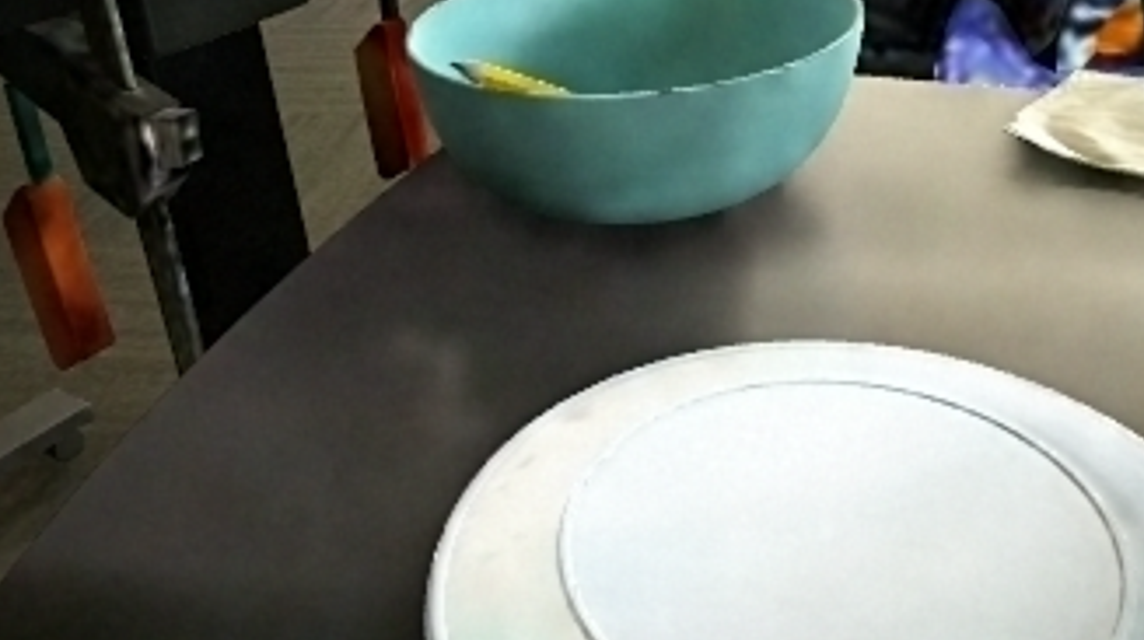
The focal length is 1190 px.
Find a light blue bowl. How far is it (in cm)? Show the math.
Position in the image: (690, 110)
Opposite edges: (417, 89), (850, 89)
Size in pixels = 850 - 417 = 433 px
Physical size ≈ 15.1 cm
Depth = focal length * physical size / size in pixels = 1190 * 15.1 / 433 = 41.5 cm
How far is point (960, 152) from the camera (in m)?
0.474
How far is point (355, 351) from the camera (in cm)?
38.4
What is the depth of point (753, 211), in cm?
44.5
